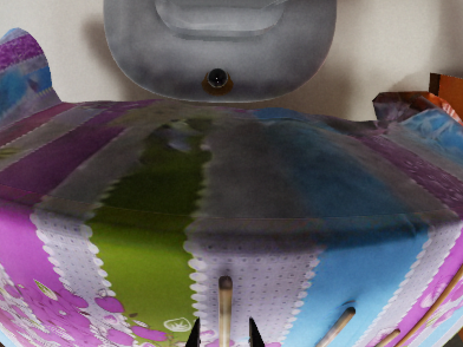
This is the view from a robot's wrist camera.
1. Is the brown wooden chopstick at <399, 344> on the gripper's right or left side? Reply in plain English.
To bring the tool in line with the brown wooden chopstick at <399, 344>, nudge it right.
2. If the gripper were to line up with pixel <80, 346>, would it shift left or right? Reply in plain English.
The lateral correction needed for pixel <80, 346> is to the left.
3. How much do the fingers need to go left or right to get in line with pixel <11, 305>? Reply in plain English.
The lateral move that lines the hand up with pixel <11, 305> is 188 mm to the left.
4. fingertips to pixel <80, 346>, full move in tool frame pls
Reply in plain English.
The TCP reaches pixel <80, 346> after a tool-frame translation of 126 mm to the left, 109 mm down and 12 mm forward.
